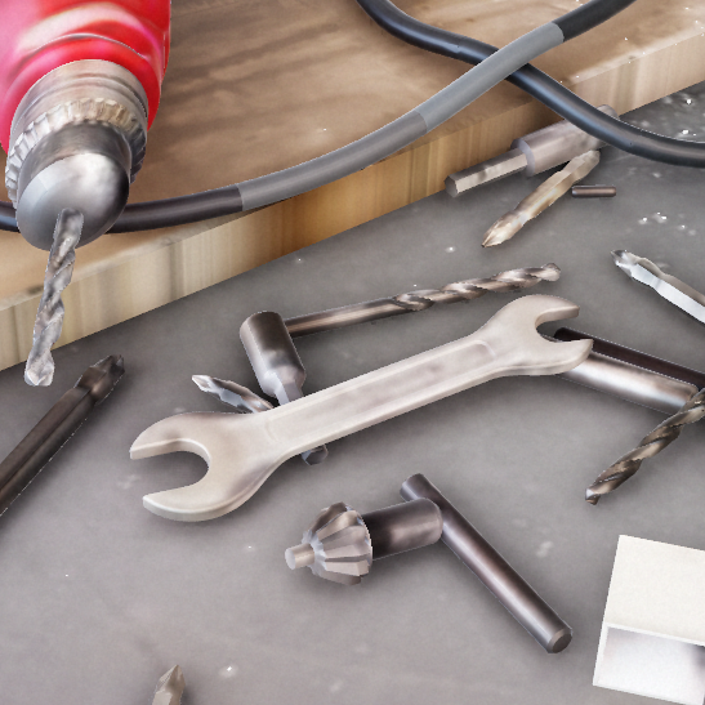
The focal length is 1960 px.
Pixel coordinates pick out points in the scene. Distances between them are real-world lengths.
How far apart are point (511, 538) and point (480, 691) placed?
0.051 metres

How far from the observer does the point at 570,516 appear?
51.5 centimetres

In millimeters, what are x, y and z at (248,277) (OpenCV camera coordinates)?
(-31, -22, 585)

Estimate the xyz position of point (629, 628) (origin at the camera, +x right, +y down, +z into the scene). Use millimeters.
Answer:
(65, 64, 456)

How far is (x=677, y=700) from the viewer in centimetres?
46.8

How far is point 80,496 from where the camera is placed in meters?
0.515

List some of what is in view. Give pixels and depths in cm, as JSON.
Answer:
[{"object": "grey drill cord", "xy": [258, 192], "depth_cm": 56.8}, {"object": "dark chuck key", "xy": [425, 509], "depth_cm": 49.8}, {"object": "small white block", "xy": [674, 621], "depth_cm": 45.8}, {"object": "red electric drill", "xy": [21, 49], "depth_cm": 55.0}]

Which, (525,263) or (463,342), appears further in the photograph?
(525,263)

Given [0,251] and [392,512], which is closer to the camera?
[392,512]

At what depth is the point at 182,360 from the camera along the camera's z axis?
0.557m

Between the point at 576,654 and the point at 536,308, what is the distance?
0.113 meters

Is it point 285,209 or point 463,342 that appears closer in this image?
point 463,342

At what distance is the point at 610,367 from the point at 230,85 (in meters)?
0.163

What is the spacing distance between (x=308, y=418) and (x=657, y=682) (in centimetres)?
11.8

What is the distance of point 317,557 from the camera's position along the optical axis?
19.05 inches

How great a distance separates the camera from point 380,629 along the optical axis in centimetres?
48.4

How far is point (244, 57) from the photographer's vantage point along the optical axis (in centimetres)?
63.7

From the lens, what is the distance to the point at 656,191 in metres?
0.625
